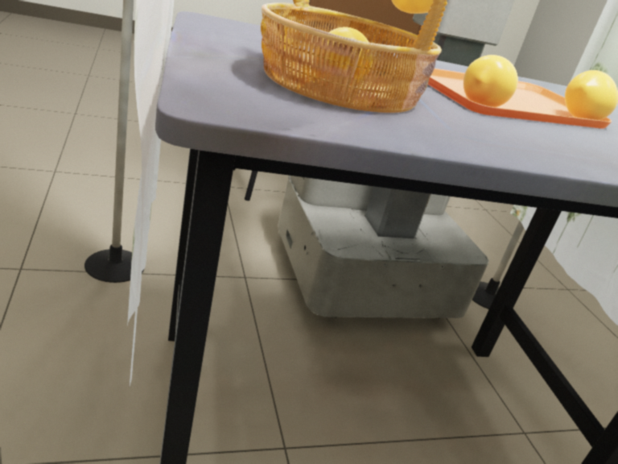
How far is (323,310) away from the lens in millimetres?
1439

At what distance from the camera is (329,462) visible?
1.116m

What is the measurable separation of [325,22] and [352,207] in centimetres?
83.1

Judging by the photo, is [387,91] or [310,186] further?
[310,186]

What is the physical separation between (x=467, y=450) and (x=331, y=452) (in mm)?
321

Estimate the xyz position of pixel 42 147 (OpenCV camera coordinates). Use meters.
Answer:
(-1.016, -0.323, 2.068)

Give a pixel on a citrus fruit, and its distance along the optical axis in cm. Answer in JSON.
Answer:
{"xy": [597, 87], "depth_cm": 86.9}

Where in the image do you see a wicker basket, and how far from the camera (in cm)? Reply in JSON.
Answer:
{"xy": [405, 83], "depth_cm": 68.6}

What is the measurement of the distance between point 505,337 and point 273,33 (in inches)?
50.76

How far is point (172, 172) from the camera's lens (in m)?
2.117

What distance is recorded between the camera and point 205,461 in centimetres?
105.6

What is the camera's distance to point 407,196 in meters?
1.463

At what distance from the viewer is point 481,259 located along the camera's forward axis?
1.519 meters

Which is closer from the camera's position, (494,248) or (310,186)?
(310,186)

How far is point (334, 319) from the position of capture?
5.033 feet

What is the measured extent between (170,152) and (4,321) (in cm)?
116.2

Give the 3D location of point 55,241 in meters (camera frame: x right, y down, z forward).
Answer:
(-0.734, 0.027, 1.569)

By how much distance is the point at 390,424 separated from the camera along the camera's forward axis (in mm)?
1242
